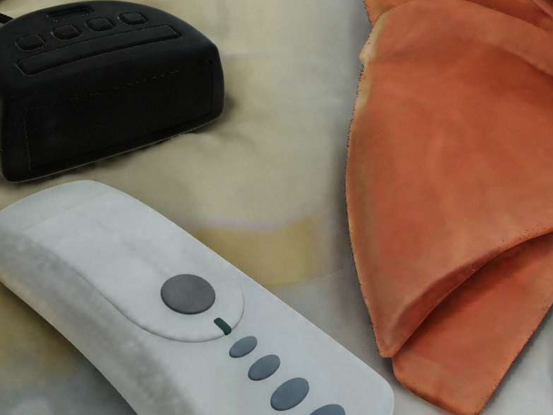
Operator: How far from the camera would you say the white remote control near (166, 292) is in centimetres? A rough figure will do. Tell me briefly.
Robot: Maybe 22 cm.
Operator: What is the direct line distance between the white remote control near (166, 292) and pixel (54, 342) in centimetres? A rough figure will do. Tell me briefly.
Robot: It's about 5 cm.
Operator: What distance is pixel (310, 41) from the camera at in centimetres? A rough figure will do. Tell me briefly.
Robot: About 40 cm from the camera.
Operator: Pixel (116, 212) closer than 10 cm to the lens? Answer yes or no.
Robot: no
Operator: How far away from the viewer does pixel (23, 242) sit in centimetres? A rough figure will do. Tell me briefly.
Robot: Maybe 23 cm.
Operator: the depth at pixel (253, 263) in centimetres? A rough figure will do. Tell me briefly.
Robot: Close to 28 cm.
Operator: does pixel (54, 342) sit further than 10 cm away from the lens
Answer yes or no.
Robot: yes
